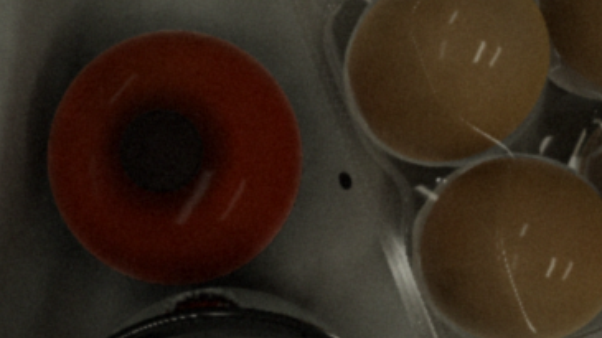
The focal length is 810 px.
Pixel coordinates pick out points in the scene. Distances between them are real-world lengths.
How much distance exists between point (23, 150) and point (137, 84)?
43mm

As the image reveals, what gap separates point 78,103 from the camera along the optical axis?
196mm

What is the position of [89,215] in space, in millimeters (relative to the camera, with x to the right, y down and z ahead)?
(-51, 11, 194)

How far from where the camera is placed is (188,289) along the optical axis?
0.231 metres

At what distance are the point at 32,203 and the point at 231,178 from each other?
6.4cm

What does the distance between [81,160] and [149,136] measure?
0.065 feet

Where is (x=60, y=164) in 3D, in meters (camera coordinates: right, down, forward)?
(-0.059, -0.001, 0.196)

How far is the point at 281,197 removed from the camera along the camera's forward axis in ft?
0.666

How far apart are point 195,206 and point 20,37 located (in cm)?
6.5

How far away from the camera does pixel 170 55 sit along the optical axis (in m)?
0.197

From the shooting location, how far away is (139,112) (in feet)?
0.629

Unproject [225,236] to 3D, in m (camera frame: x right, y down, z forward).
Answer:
(-0.018, 0.016, 0.197)

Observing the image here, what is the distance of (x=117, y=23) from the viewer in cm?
23.2

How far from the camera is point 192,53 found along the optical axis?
19.8 centimetres

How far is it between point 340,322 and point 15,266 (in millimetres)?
93

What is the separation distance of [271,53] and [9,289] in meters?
0.099

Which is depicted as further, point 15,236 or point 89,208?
point 15,236

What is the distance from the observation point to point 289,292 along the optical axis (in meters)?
0.233

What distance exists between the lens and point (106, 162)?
7.53 inches
